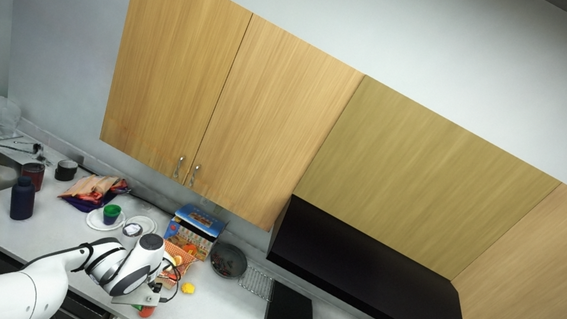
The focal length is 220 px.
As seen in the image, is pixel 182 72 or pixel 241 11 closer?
pixel 241 11

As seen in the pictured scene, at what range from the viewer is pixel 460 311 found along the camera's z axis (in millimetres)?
856

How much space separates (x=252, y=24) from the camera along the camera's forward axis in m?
0.77

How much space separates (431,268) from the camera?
95.0 centimetres

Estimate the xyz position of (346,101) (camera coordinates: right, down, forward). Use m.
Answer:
(0.226, -0.211, 0.810)

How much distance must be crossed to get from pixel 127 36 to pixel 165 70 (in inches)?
7.65

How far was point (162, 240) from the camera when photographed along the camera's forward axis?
675 mm

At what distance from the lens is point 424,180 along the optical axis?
0.85 meters

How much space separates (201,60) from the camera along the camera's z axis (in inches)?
32.43

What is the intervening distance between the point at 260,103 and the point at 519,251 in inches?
45.59

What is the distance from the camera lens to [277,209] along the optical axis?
96.8 centimetres

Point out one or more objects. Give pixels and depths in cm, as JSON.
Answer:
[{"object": "blue food box", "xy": [203, 227], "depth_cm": 121.2}, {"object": "white plate", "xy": [97, 221], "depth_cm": 114.7}, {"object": "wooden cabinet door", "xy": [202, 33], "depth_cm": 79.6}, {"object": "dark blue bottle", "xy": [27, 196], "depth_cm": 93.2}, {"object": "bag", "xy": [87, 187], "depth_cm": 123.2}]

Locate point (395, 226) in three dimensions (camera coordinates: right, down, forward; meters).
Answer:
(0.456, 0.277, 0.916)

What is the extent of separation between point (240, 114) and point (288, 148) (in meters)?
0.24

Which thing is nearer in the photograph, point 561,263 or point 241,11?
point 241,11

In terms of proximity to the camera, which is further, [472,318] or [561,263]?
[472,318]

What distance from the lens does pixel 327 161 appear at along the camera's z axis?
2.859 ft

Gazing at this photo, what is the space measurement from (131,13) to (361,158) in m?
1.04
